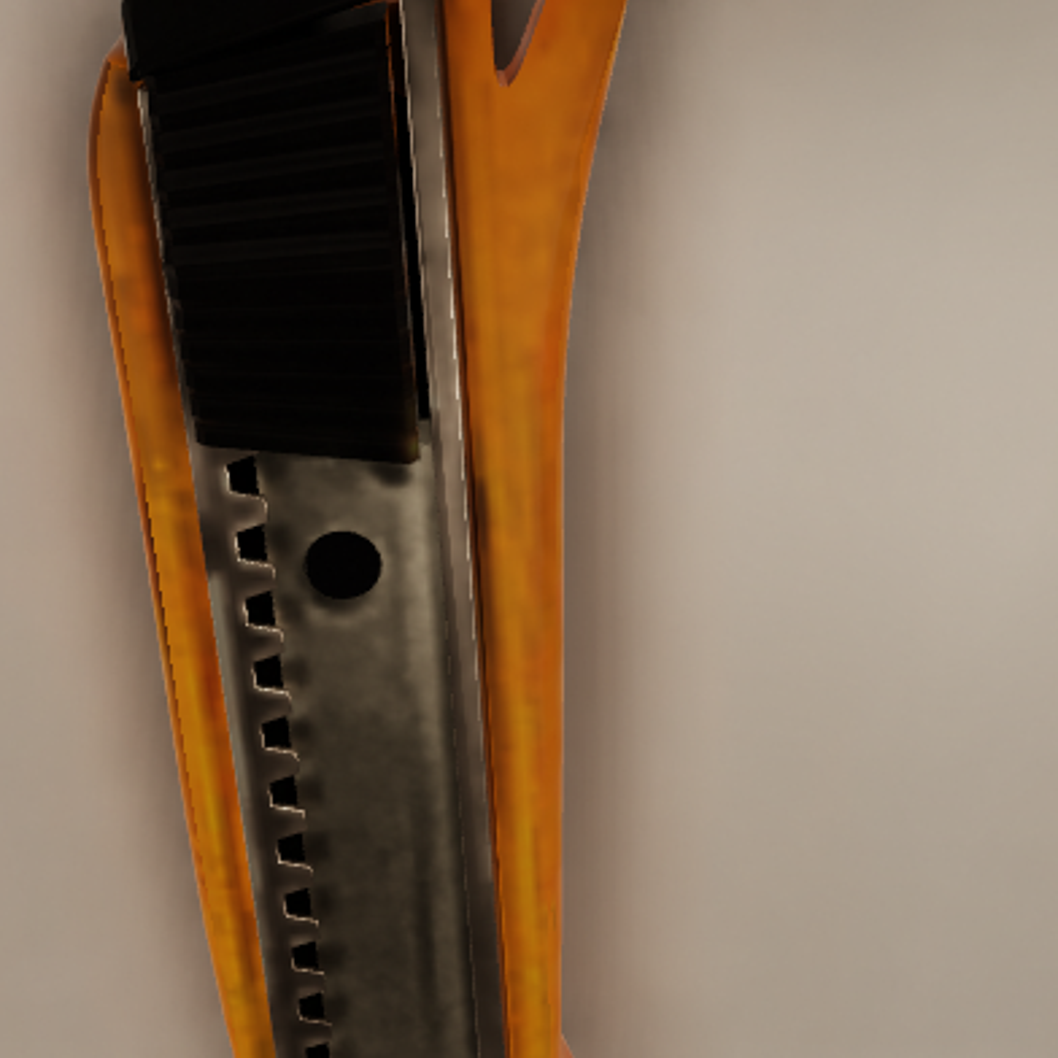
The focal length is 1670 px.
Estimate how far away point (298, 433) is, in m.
0.112
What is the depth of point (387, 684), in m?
0.123
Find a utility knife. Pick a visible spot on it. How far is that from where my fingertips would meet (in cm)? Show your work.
Where the fingertips would meet: at (448, 357), depth ≈ 7.9 cm
Utility knife: at (336, 530), depth ≈ 11.8 cm
Forward = object depth − fingertip depth = 11.8 − 7.9 = 3.9 cm
Right of the fingertips ≈ -0.9 cm
Down from the fingertips ≈ 1.1 cm
Straight-line distance = √(forward² + right² + down²) = √(3.9² + (-0.9)² + 1.1²) = 4.2 cm
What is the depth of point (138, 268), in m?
0.108
